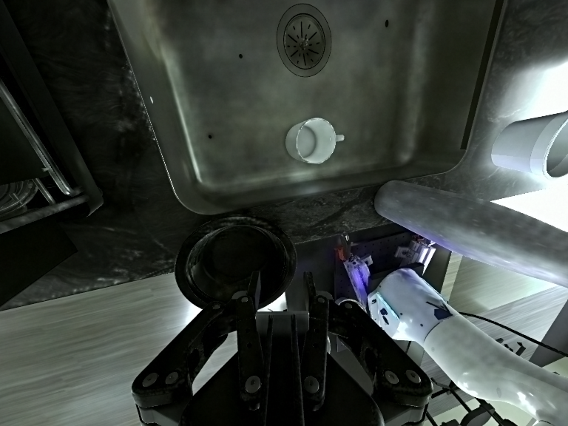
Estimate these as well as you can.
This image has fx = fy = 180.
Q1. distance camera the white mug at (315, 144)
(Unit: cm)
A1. 41.3 centimeters or so.

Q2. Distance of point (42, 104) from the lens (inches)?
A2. It's about 6.7 inches away.

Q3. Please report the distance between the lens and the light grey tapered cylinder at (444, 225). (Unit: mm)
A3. Roughly 218 millimeters from the viewpoint.

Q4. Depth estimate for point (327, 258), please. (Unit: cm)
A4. 52.2 centimeters or so.

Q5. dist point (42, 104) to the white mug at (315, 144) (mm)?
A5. Roughly 388 millimeters in a straight line.

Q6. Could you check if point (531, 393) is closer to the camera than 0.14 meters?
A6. no

